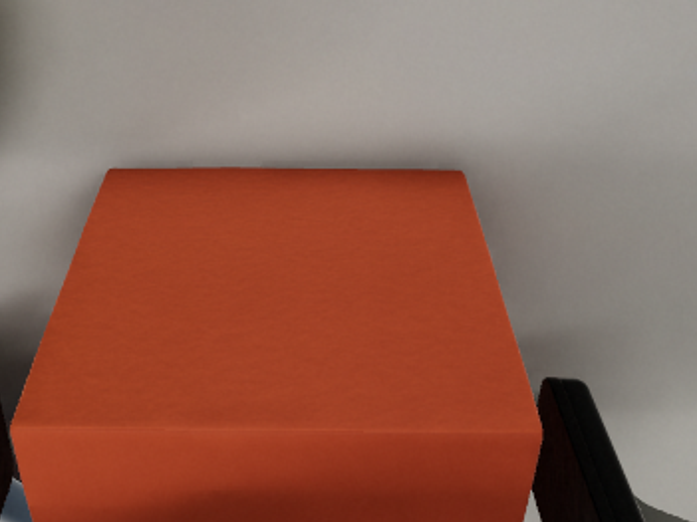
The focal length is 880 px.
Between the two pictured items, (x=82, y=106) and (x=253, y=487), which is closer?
(x=253, y=487)

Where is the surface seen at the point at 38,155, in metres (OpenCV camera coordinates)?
(-0.053, -0.018, 0.147)

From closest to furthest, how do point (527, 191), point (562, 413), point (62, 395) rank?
1. point (62, 395)
2. point (562, 413)
3. point (527, 191)

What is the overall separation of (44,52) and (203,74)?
0.026 metres

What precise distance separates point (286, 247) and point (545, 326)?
0.066 meters

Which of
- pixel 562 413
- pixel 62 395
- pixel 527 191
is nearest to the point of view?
pixel 62 395

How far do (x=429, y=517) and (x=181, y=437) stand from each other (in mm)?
33

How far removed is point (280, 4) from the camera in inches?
5.25

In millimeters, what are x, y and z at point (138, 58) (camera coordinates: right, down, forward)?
(-34, -32, 137)

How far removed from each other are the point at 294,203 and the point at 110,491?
0.055m

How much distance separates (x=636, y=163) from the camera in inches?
6.03

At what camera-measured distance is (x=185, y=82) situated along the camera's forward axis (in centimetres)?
14.0

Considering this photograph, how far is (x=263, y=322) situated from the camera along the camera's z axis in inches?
4.57

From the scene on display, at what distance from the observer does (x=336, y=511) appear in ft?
0.359

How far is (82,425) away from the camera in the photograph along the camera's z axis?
0.328 ft

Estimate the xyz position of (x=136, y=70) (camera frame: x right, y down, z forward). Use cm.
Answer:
(-3.4, -3.1, 13.9)

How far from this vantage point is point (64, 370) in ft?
0.351

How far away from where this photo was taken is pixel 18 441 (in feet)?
0.329

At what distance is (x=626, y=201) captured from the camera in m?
0.158

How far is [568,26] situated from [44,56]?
83 millimetres

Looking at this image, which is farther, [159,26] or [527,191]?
[527,191]

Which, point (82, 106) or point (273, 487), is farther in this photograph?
point (82, 106)

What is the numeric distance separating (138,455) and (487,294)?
0.170ft
